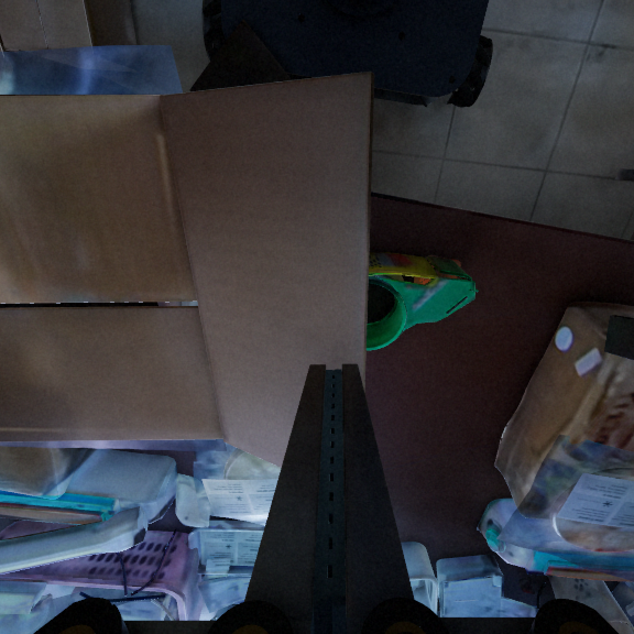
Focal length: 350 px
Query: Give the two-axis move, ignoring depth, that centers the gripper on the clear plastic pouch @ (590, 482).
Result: 26.9 cm right and 24.9 cm down
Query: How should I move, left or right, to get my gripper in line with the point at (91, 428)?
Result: left
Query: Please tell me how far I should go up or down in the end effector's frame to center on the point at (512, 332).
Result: 11.7 cm down
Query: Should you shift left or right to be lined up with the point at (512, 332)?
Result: right
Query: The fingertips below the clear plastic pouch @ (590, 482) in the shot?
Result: no
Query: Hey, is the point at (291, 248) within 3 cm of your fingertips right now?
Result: no
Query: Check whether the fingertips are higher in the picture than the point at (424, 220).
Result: no
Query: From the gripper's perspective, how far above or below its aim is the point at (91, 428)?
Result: 7.3 cm down
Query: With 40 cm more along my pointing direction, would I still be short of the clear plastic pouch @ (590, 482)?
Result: no
